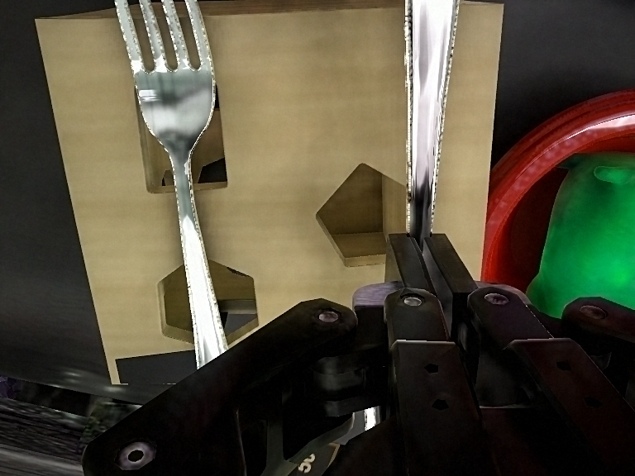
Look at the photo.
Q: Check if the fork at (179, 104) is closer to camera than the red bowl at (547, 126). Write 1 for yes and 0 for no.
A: 1
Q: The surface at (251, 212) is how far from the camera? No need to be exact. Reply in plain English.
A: From where the picture was taken, the surface at (251, 212) is about 21 cm away.
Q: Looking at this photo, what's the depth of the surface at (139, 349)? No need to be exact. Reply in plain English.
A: In this image, the depth of the surface at (139, 349) is roughly 23 cm.
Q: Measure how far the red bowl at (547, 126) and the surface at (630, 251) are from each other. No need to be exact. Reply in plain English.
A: Going straight from the red bowl at (547, 126) to the surface at (630, 251) covers 7 cm.
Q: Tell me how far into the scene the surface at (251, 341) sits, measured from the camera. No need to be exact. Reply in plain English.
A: In camera coordinates, the surface at (251, 341) has a depth of 11 cm.
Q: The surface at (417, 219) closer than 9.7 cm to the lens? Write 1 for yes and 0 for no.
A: 0
